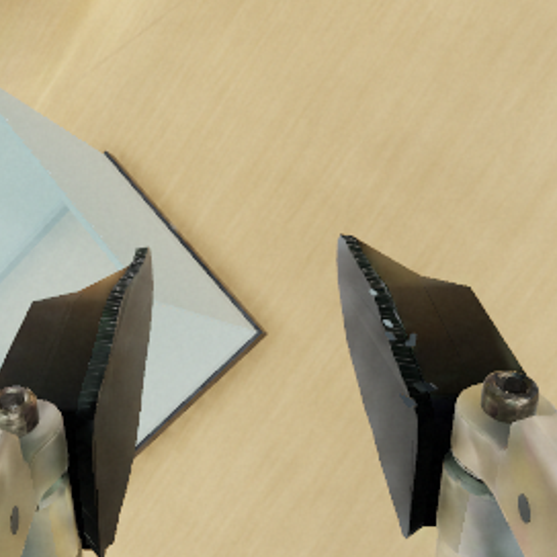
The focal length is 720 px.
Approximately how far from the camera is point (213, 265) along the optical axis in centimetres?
28.1

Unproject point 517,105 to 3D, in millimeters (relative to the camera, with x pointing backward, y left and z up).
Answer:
(-260, -81, 59)

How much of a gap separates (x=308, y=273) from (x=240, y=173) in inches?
1.95

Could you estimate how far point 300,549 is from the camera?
0.834ft

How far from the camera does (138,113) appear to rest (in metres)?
0.302

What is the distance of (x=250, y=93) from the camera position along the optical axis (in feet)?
0.948

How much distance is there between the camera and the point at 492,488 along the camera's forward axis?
0.071 m

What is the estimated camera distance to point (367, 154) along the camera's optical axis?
27.2 cm

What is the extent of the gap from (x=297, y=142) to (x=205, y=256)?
0.186 ft

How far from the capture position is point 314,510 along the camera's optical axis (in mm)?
255

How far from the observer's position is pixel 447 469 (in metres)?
0.077

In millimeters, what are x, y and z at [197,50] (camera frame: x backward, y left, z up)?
(-299, 35, 95)

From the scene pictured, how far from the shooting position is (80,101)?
0.311 meters

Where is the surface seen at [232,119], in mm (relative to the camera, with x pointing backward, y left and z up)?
(-289, 20, 63)
